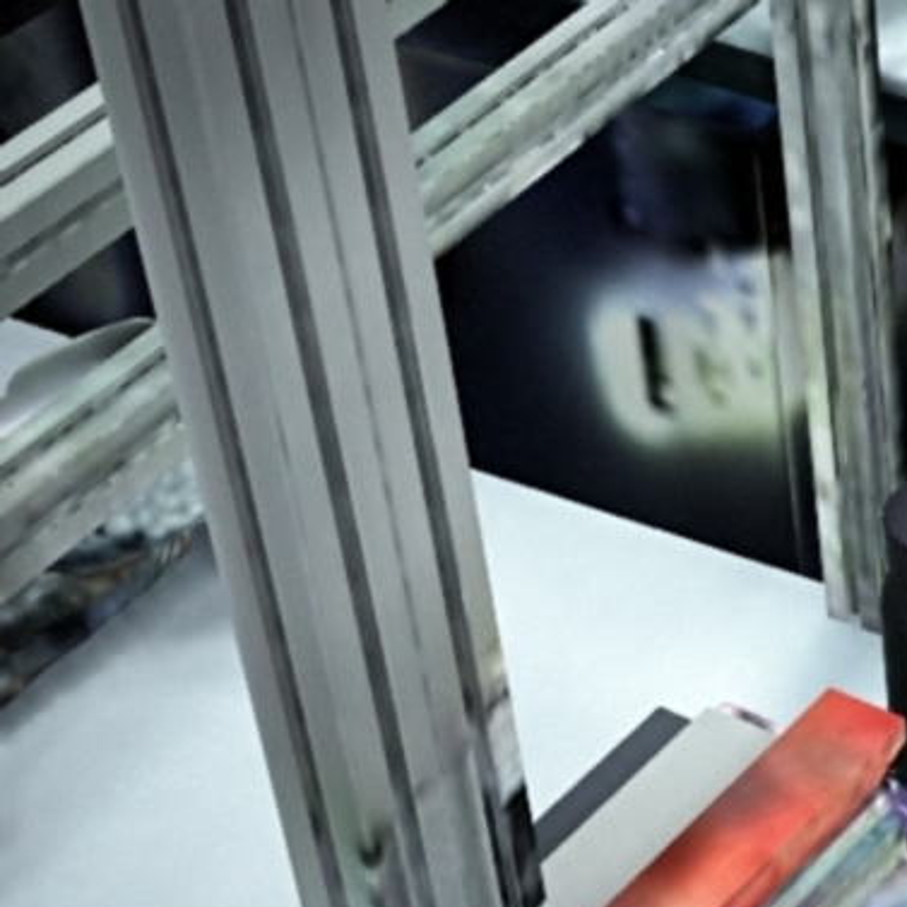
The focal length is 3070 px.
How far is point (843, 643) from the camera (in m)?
1.782
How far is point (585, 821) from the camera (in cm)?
145.4
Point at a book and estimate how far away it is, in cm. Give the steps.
Location: (785, 790)
Opposite edges: (703, 810), (778, 887)
Size in the image = sqrt((778 - 703)^2 + (887 - 810)^2) = 107 px
Real size: about 5.0 cm
Distance from the camera = focal length * real size / size in the image = 3070 * 5.0 / 107 = 143.5 cm
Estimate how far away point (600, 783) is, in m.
1.496
